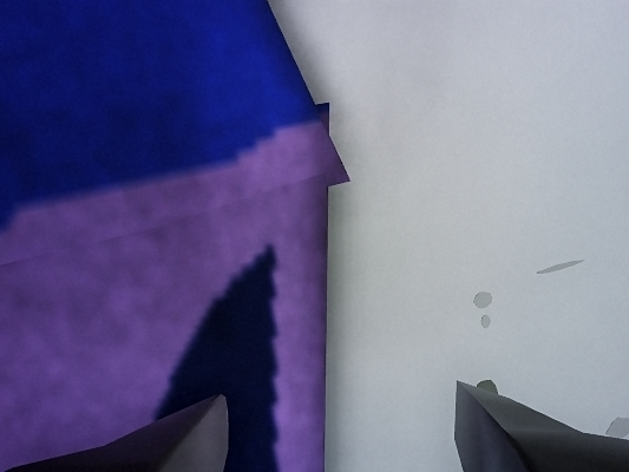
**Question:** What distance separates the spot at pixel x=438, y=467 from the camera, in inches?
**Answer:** 5.2in

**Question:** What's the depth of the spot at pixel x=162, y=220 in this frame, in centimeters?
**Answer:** 10.1cm

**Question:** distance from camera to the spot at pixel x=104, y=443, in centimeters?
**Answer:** 10.0cm

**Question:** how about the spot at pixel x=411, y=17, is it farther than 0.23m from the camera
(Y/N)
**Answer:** N

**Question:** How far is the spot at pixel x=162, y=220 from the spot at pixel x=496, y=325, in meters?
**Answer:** 0.068m

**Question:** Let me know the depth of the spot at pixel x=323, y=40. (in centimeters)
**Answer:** 12.7cm

